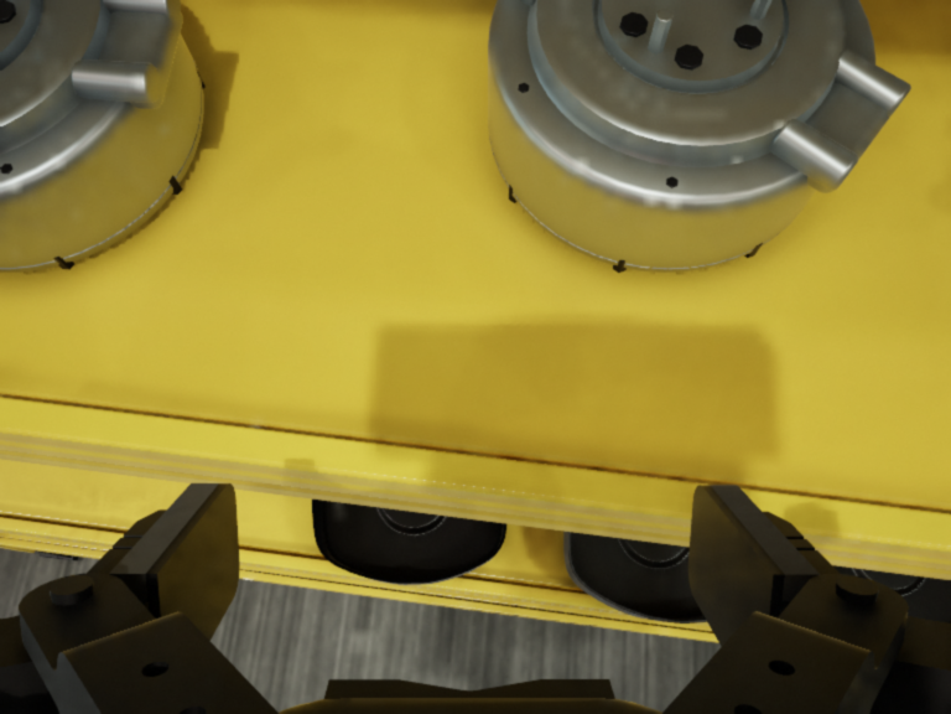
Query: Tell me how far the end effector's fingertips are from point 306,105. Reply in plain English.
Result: The distance from the fingertips to point 306,105 is 13.9 centimeters.
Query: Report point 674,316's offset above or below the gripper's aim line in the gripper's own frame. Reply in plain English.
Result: To bring the jaws onto point 674,316 vertically in the wrist view, the gripper should travel 3.0 centimeters up.
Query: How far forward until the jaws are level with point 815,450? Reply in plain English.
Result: Depth-wise, along the approach, point 815,450 lies in front of the fingers by 4.0 centimeters.
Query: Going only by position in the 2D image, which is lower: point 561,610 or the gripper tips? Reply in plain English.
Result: In the 2D image, point 561,610 appears lower than the gripper tips.
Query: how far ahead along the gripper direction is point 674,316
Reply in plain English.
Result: The forward offset of point 674,316 from the gripper's fingertips along the tool axis is 6.0 centimeters.
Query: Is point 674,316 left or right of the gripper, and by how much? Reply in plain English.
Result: With respect to the gripper tips, the lateral displacement of point 674,316 is 5.5 centimeters to the right.
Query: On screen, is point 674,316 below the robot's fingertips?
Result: No.
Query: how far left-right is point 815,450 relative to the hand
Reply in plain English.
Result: The lateral offset of point 815,450 from the gripper fingertips is 8.7 centimeters to the right.
